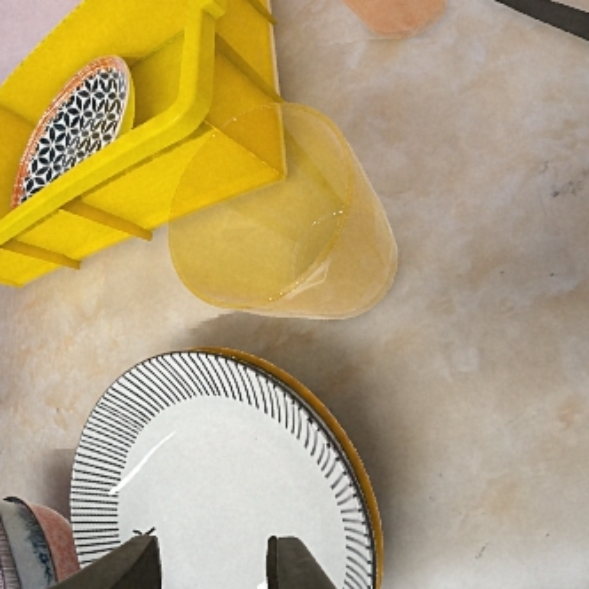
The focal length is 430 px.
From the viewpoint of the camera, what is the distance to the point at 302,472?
19.8 cm

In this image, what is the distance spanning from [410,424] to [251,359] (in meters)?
0.084

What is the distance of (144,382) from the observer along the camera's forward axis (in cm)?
23.3

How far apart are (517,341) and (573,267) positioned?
0.044m

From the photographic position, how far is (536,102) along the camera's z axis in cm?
19.3

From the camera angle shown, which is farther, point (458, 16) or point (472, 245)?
point (458, 16)

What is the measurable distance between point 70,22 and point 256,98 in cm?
24.9

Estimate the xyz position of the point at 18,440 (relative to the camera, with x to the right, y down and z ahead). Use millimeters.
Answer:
(-282, 159, 369)

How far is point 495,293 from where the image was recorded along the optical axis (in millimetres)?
190

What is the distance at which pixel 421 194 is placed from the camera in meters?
0.219

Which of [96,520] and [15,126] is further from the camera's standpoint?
[15,126]

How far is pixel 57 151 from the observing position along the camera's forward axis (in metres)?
0.415

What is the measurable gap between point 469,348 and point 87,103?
437mm

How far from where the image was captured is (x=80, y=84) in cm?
39.1

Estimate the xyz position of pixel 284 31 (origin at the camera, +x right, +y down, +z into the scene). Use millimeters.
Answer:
(-4, -208, 299)

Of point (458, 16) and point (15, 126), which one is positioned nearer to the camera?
point (458, 16)

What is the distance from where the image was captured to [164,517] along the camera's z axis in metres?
0.235
